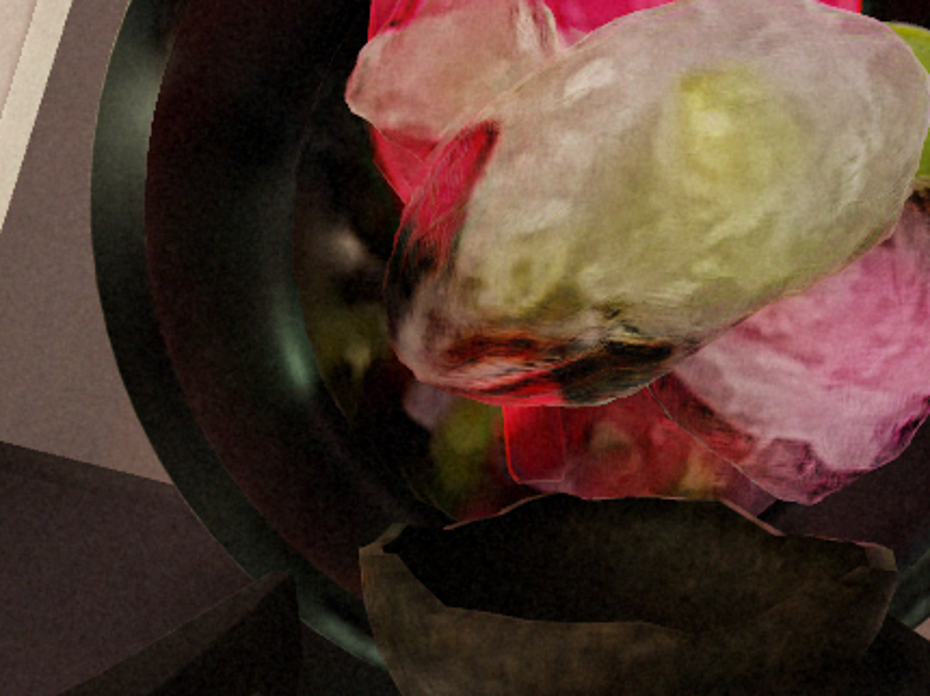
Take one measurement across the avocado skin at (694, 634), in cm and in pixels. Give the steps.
Real span ≈ 4.9 cm
Edges: (374, 634), (875, 634)
Span in the image = 875 - 374 = 501 px
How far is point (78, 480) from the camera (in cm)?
34.0
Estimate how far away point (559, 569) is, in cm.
14.2
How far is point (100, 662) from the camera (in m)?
0.215
